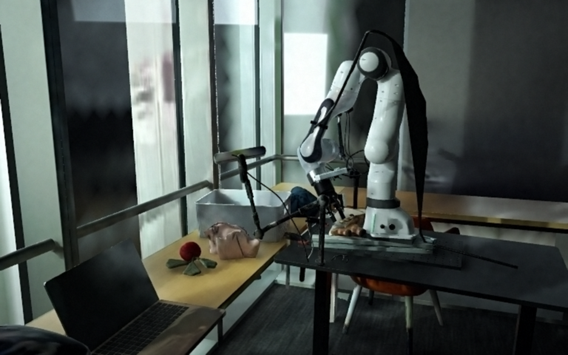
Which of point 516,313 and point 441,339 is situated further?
point 516,313

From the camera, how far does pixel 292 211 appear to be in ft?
7.690

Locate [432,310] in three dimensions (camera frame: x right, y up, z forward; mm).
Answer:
(947, -848, 2967)

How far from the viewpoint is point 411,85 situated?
1.534m

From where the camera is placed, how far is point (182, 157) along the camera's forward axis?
7.923 ft

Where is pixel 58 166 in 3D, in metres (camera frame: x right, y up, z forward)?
(-0.684, 0.033, 1.411)

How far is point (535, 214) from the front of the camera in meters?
2.412

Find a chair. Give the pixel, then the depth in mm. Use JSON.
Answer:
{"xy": [416, 291], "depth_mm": 2427}

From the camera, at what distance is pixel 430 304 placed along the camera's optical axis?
3028 mm

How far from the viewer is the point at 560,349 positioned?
252.1 cm

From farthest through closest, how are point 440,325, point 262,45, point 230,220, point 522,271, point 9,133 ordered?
point 262,45
point 440,325
point 230,220
point 522,271
point 9,133

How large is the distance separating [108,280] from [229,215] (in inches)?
29.81

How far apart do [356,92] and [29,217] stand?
123.0 centimetres

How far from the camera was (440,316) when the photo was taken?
2.748 metres

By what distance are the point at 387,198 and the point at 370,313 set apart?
1374 millimetres

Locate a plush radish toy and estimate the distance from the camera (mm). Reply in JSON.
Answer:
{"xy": [192, 248], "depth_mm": 1695}

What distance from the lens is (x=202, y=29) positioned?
2249 mm

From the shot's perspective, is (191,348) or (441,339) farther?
(441,339)

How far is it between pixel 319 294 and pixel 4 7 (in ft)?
5.031
